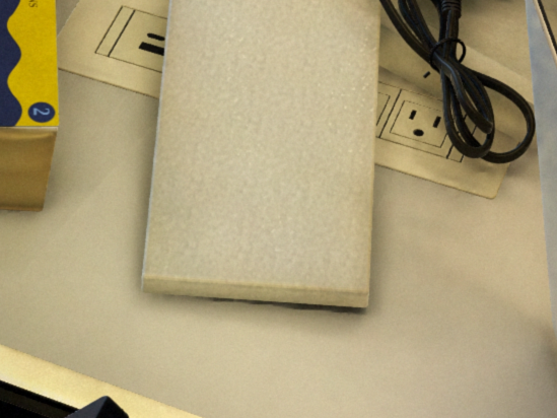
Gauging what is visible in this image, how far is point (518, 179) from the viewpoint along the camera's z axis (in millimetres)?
1690

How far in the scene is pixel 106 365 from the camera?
156.3 centimetres

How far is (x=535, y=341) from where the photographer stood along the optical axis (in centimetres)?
160.6

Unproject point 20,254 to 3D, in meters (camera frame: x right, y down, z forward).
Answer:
(-0.123, 0.021, 1.611)

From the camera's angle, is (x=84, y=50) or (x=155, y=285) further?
(x=84, y=50)

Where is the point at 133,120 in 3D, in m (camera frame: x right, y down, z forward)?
(-0.072, -0.044, 1.690)

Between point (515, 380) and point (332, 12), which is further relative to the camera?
point (332, 12)

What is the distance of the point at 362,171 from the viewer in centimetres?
164.2

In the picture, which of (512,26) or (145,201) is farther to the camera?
(512,26)

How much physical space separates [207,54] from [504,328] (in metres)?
0.211

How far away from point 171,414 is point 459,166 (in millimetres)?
232

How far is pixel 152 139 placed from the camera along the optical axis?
1.681 metres

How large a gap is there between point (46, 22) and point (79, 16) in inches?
2.99

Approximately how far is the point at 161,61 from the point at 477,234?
0.629ft

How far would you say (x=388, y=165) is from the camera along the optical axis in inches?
66.28

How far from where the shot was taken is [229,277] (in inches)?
62.76

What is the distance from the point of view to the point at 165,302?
159.8cm
